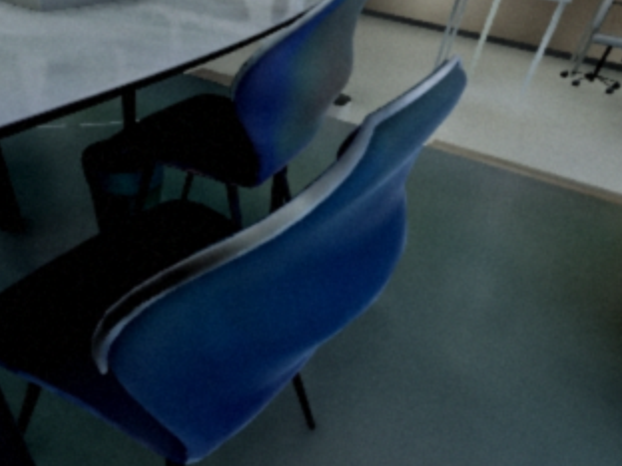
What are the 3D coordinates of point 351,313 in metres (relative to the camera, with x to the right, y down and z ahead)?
(0.036, 0.073, 0.396)

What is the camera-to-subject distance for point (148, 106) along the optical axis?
7.656ft

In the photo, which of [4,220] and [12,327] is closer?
[12,327]

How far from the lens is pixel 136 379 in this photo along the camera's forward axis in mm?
342

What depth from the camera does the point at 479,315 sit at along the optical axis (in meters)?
1.392

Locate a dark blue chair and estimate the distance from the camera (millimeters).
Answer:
(202, 341), 322 millimeters

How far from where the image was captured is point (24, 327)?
54.7 centimetres

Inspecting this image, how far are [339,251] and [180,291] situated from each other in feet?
0.425

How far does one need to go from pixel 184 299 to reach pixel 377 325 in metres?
1.050

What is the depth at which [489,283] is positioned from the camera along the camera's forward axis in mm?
1533

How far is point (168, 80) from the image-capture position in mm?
2693

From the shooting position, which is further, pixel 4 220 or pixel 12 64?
pixel 4 220

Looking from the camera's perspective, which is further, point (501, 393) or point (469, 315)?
point (469, 315)

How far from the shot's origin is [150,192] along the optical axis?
1.316 m

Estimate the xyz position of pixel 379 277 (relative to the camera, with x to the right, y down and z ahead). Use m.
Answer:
(0.063, 0.042, 0.414)

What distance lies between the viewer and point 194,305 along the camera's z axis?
11.88 inches

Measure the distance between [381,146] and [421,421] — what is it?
94.9cm

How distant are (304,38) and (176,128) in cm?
45.7
